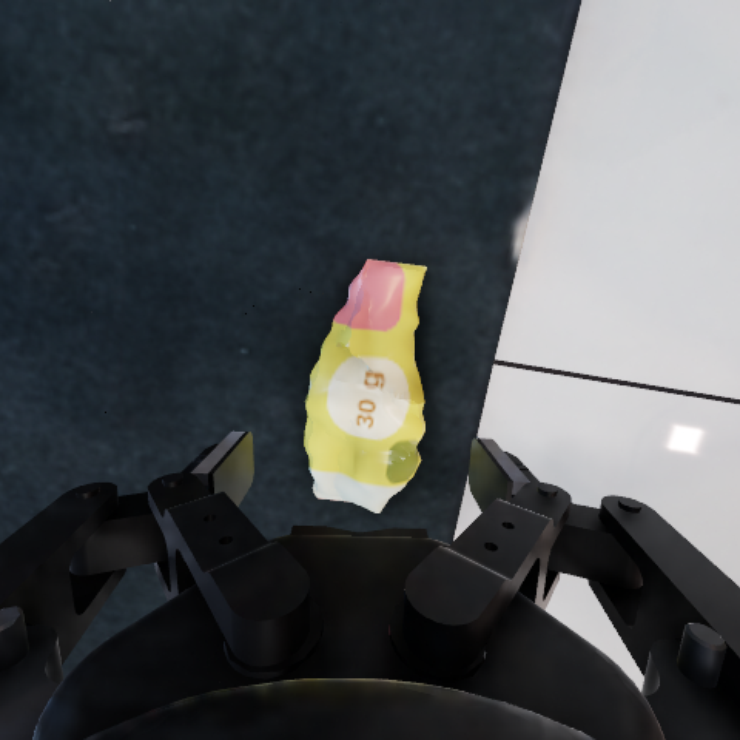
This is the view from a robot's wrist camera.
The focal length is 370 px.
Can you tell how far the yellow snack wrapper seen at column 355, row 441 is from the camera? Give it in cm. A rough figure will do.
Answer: Approximately 19 cm.
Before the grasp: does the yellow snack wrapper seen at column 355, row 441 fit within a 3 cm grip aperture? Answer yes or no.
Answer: No
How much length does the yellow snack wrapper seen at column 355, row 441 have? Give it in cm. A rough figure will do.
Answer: 13 cm, roughly.
